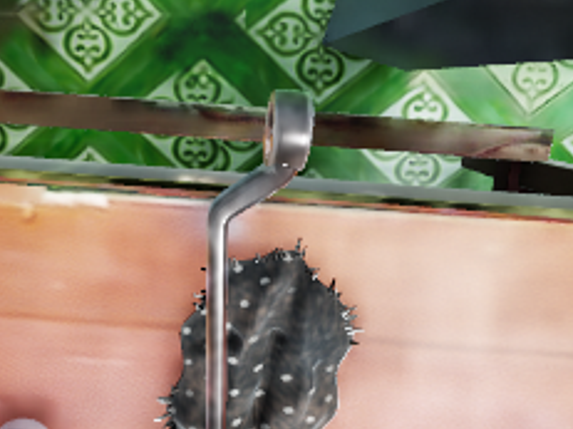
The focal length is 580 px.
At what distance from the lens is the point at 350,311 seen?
0.23 meters

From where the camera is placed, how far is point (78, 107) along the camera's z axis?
67.9cm

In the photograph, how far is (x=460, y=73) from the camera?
37.66 inches

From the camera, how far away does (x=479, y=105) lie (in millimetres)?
974

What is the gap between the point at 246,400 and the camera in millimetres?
223

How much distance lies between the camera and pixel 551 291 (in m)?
0.25

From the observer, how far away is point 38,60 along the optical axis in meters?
0.86
